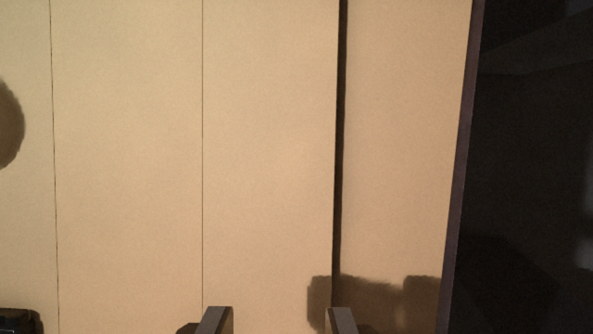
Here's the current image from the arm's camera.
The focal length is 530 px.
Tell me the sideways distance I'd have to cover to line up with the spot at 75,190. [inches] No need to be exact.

Left: 3 inches

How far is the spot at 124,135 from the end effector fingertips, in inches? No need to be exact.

Around 4 inches

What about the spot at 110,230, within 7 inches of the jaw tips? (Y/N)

Y

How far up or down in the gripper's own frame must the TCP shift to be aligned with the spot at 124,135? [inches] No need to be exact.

Up: 2 inches

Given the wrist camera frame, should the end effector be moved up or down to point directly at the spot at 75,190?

Up

